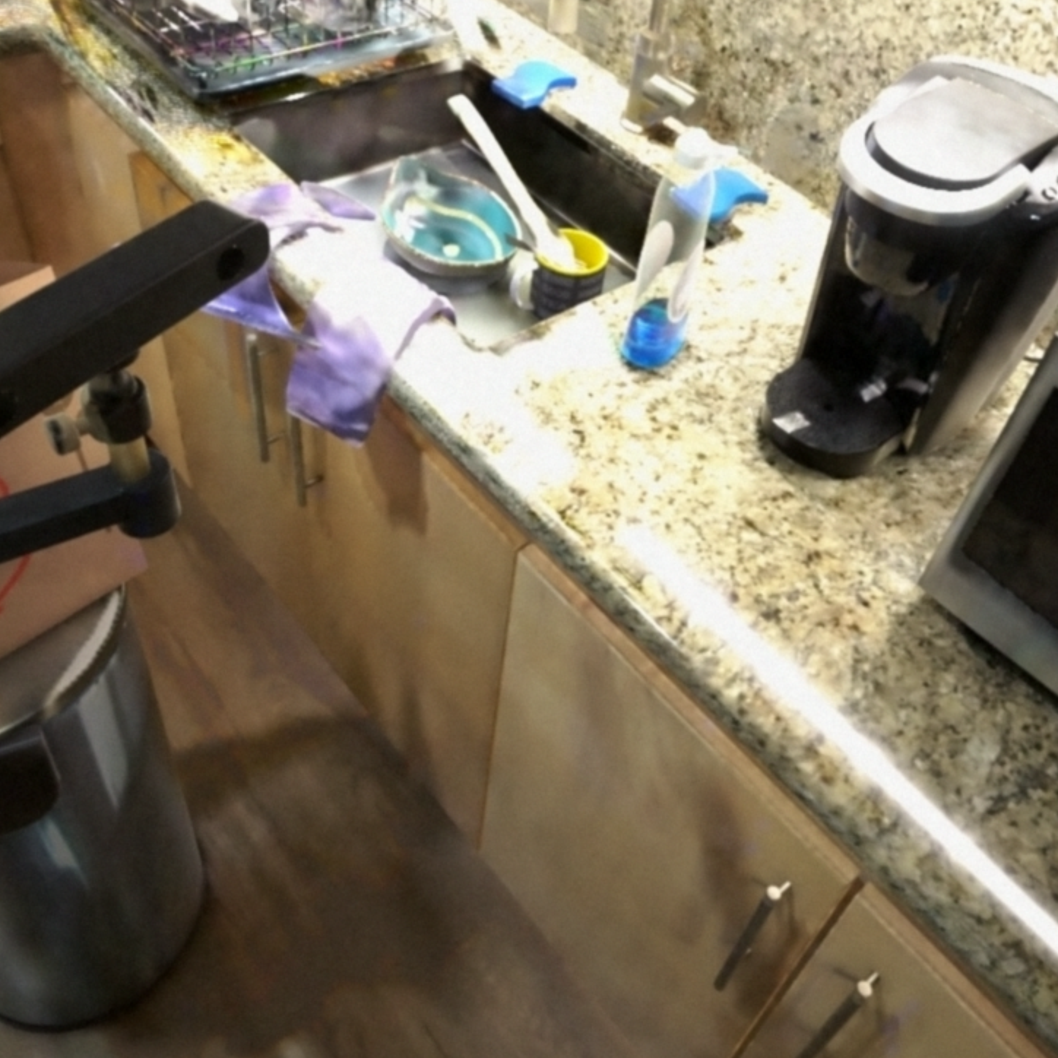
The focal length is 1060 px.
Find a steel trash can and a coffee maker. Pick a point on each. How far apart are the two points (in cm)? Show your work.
Steel trash can: pixel (34, 817), depth ≈ 95.9 cm
Coffee maker: pixel (908, 219), depth ≈ 79.6 cm
Difference in the image plane ≈ 90.3 cm
Depth difference = 95.9 - 79.6 = 16.3 cm
Distance = √(difference in the image plane² + depth difference²) = √(90.3² + 16.3²) = 91.8 cm
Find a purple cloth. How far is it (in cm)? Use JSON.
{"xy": [288, 208], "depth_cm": 112.5}
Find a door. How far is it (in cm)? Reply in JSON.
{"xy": [621, 840], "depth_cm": 108.1}
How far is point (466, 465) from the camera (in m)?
0.933
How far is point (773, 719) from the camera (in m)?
0.774
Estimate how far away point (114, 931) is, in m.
1.200
